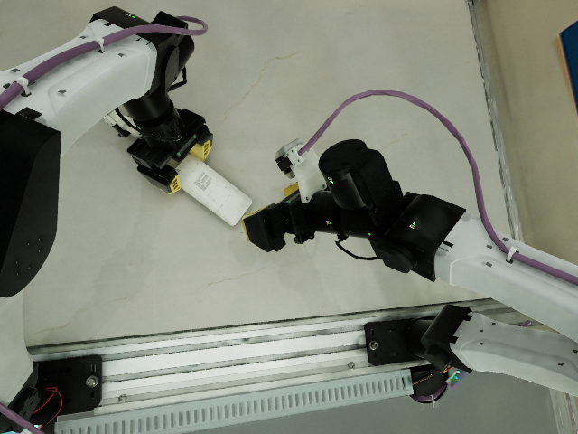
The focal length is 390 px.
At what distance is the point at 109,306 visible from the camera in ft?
1.900

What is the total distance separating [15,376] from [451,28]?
0.973 meters

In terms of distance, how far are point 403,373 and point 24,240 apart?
0.604 m

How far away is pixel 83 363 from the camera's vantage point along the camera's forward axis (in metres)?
0.548

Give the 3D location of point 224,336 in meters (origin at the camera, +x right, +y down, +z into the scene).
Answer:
(-0.101, 0.186, 0.611)

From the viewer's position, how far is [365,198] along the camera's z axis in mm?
433

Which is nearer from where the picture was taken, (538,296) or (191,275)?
(538,296)

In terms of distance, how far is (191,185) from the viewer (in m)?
0.624

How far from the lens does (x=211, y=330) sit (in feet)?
2.007

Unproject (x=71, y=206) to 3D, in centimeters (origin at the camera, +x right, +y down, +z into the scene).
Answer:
(-33.0, -1.6, 59.5)

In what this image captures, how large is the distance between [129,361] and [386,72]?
2.283 ft

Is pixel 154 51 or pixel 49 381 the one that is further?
pixel 49 381

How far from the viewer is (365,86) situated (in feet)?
2.538

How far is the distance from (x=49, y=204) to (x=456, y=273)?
1.179 feet

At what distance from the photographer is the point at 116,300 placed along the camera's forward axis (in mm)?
583

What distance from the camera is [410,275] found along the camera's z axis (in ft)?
2.331

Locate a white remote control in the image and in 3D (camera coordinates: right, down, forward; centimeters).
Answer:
(209, 191), at (-12.7, -4.1, 63.0)
